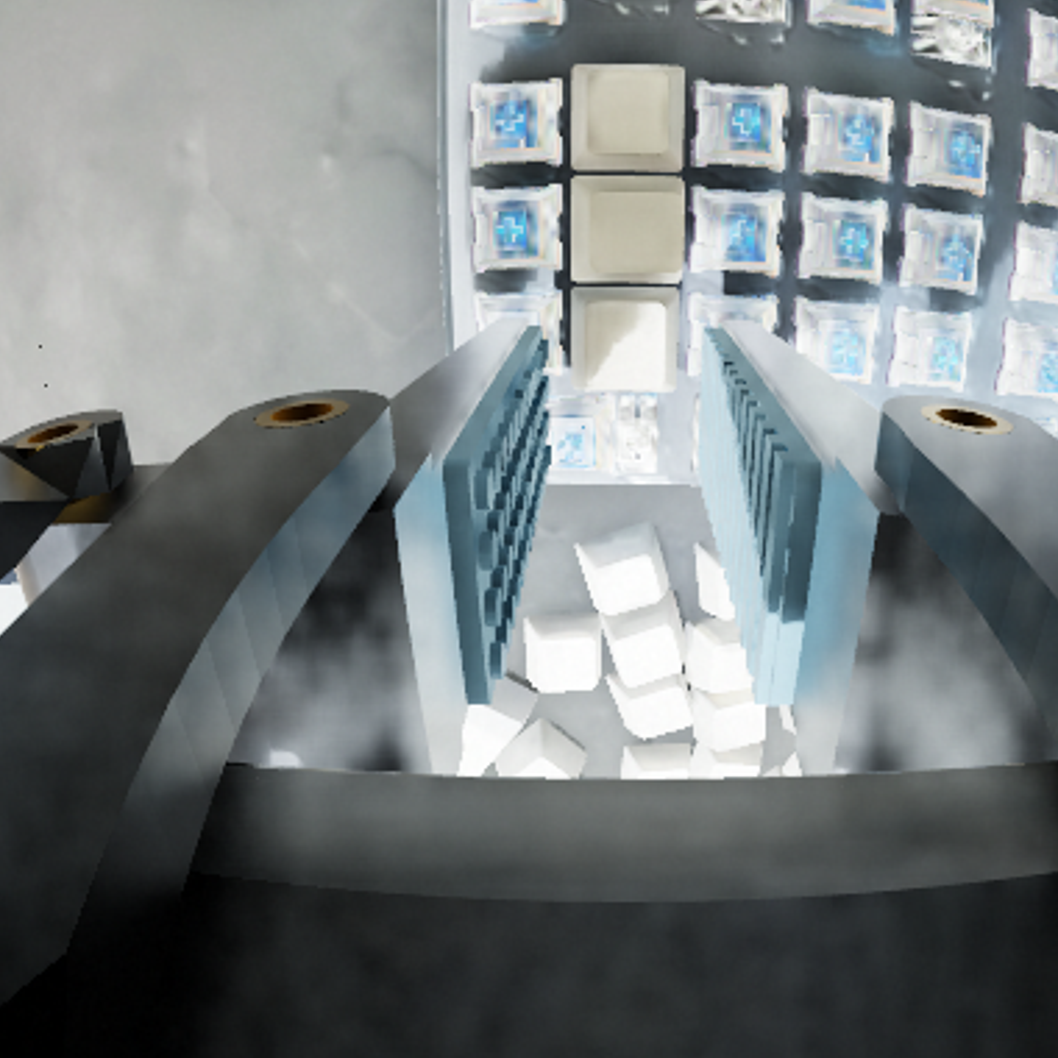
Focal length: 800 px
I need the width of the keycap seen at x=608, y=561.
0.017m
Distance of the keycap seen at x=608, y=561 relative to the small keycap seen at x=619, y=107?
0.096m
Of the keycap seen at x=608, y=561 and the small keycap seen at x=619, y=107, which is a longer way from the camera?
the keycap
